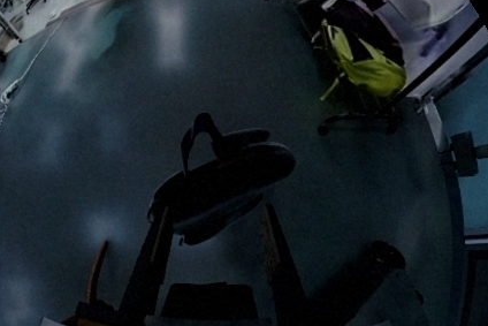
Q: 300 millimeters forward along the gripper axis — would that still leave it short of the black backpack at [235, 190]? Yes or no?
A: no
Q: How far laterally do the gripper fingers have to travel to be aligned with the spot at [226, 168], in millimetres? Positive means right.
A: 11
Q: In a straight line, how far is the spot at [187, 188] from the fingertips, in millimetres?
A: 131
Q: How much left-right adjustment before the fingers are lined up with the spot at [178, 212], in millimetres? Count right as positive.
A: -52
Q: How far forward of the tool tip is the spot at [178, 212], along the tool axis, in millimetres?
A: 103
